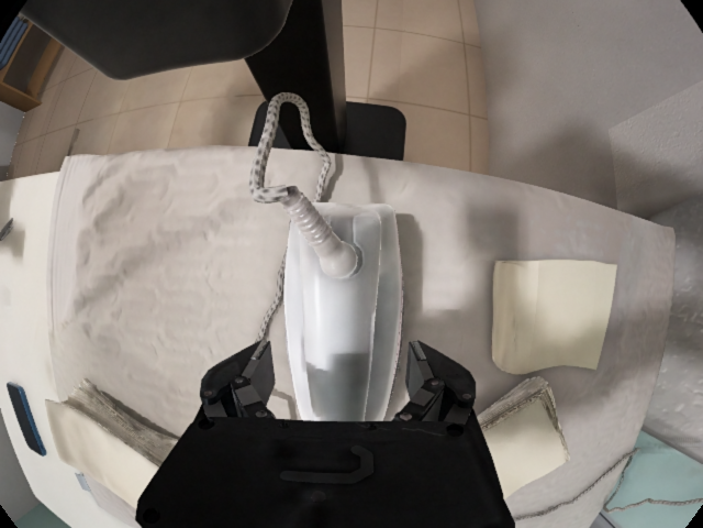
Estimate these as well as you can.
Is the surface at (264, 9) farther from the camera than the surface at (213, 431), or is it the other way around?
the surface at (264, 9)
What is the depth value of the surface at (589, 326)?
about 0.248 metres
how far is the surface at (264, 9) from the surface at (75, 259) in real life
about 0.345 metres
How distant is the surface at (213, 431) from the surface at (605, 220)?
about 0.398 metres
If I'm looking through this camera, how far away is the surface at (573, 234)?
about 0.252 metres
Say the depth of the surface at (584, 378).
about 0.251 metres
Give the depth of the surface at (605, 220) relative to the camera.
about 0.252 metres
Give me the depth of the surface at (75, 259).
about 0.247 metres
